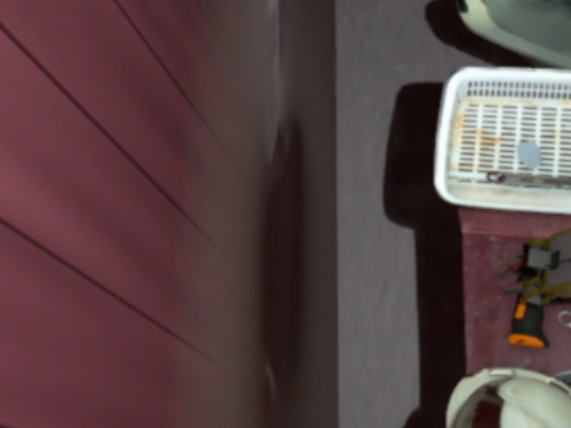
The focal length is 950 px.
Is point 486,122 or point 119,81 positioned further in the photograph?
point 486,122

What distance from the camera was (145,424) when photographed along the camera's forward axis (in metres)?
1.273

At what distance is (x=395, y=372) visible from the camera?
258.8 centimetres

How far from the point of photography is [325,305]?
2.510 metres

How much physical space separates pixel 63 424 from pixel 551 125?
100.5cm

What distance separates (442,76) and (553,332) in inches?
57.14

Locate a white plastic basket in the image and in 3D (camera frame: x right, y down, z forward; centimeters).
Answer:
(561,116), at (48.7, -17.2, 165.7)

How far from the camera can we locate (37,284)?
1014 mm

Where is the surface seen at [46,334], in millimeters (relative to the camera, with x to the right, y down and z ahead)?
(-250, 126, 1027)

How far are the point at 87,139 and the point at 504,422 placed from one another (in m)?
0.703

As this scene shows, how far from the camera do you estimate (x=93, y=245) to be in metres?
1.153

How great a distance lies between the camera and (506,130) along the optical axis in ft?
5.489

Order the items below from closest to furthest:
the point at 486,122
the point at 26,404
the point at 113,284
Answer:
the point at 26,404 < the point at 113,284 < the point at 486,122

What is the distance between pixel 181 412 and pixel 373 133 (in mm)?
1586

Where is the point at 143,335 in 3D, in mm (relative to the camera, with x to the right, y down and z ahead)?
(-187, 161, 1287)

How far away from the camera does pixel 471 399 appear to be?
1.436 meters

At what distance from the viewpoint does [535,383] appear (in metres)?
1.426

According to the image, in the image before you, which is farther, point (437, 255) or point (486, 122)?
point (437, 255)
